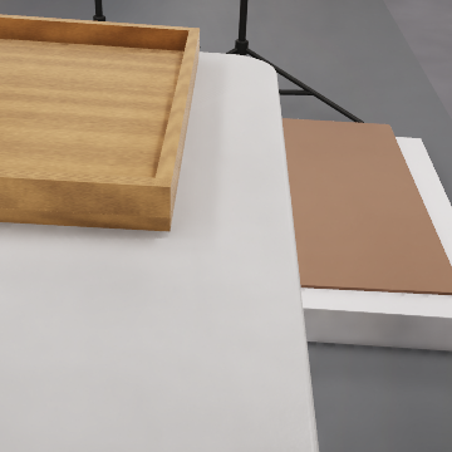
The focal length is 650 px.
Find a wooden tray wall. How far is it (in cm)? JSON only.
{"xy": [45, 197], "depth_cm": 30.8}
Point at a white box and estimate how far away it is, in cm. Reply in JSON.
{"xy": [403, 313], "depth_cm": 135.3}
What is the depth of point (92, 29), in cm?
51.6
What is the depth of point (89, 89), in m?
0.44
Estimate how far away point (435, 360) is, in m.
1.38
